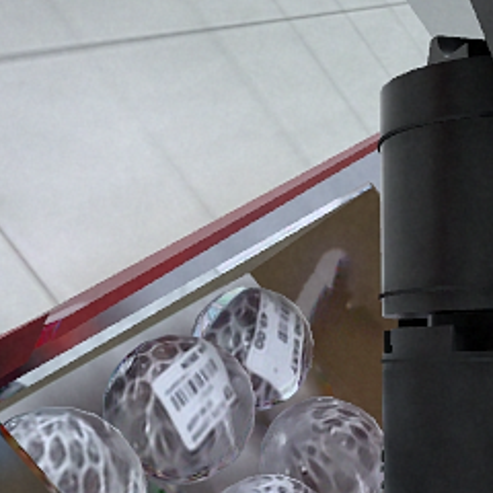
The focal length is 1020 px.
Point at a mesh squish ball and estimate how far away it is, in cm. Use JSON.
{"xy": [200, 415], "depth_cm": 33.2}
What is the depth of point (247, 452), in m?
0.42
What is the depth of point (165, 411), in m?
0.33
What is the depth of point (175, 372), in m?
0.33
